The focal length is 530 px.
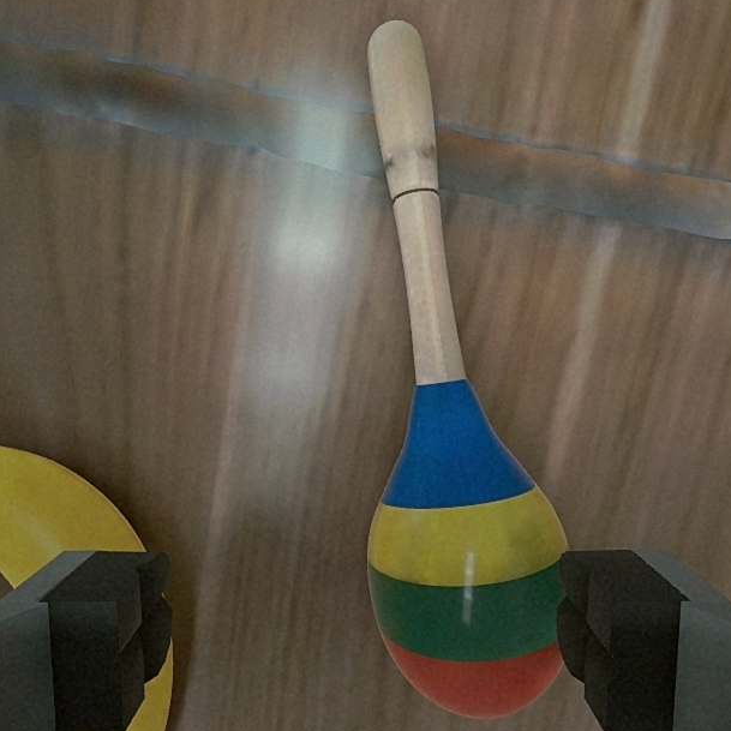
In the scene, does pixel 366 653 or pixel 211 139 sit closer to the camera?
pixel 211 139

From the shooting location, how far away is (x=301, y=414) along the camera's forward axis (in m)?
0.174

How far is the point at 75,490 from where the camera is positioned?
154 mm

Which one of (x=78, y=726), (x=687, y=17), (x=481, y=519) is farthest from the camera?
(x=687, y=17)

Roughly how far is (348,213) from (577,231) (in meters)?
0.073

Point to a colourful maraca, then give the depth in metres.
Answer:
[465, 523], 0.128 metres

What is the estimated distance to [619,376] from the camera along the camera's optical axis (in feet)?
0.570

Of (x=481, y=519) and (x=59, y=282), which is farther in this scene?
(x=59, y=282)

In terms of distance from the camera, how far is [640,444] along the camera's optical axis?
0.176 m

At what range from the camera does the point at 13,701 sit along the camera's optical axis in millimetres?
61

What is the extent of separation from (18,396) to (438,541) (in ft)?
0.464

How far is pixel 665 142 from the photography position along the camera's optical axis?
16.5 cm

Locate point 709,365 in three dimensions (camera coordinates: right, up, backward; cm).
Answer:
(11.3, 0.0, -17.4)

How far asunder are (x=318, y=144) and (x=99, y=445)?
120mm

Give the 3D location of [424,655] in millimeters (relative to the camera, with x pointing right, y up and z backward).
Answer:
(14, -71, -128)

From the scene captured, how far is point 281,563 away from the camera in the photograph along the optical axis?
17.9 centimetres

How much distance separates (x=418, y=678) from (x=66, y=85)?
19.6 cm

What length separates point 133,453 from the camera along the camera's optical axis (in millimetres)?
174
